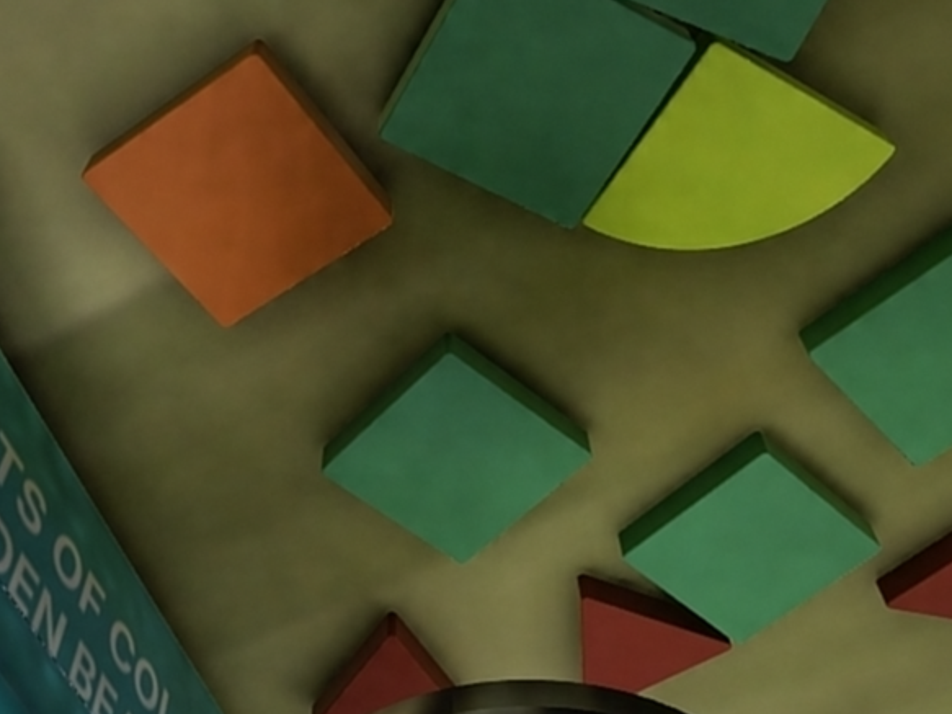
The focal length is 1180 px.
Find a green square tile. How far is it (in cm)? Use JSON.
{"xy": [423, 453], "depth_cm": 15.3}
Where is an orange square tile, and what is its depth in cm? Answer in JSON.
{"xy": [252, 133], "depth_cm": 13.0}
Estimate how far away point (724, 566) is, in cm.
16.3
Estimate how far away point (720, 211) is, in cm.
13.5
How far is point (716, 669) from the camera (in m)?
0.181
